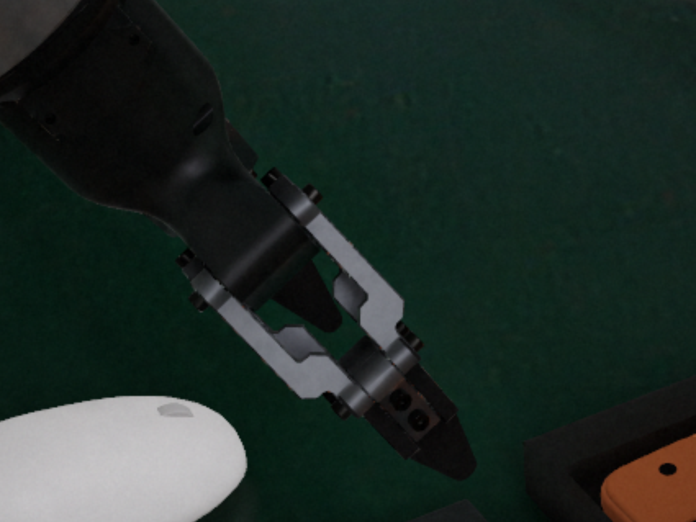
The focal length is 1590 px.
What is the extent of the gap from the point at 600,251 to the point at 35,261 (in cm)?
25.4

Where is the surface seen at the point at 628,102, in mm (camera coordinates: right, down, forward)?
(140, -79, 793)

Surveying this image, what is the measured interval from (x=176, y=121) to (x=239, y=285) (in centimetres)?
4.3

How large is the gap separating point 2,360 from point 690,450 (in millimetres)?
288

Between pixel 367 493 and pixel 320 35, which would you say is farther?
pixel 320 35

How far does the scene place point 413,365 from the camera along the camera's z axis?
15.81 inches

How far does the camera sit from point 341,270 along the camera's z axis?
41.1 cm

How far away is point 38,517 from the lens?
1.725ft

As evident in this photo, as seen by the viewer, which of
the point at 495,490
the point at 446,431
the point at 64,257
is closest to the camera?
the point at 446,431

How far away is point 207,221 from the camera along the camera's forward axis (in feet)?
1.29

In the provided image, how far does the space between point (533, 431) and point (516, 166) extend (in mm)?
197

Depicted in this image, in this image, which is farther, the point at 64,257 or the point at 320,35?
the point at 320,35

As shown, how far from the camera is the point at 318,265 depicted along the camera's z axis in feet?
2.28

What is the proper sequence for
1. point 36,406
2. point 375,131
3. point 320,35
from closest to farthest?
point 36,406, point 375,131, point 320,35

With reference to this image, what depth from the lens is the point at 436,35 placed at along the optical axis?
0.88 m

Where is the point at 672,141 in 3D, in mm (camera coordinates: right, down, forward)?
(154, -57, 755)

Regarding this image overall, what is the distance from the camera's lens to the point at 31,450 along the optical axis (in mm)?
534

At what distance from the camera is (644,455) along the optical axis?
54.7 centimetres

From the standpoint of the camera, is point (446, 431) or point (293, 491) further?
point (293, 491)

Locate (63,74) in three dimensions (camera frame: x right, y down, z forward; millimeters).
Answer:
(-66, -43, 366)

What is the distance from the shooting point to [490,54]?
2.798ft

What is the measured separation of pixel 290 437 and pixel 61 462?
0.10 m

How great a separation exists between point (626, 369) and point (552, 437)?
79mm
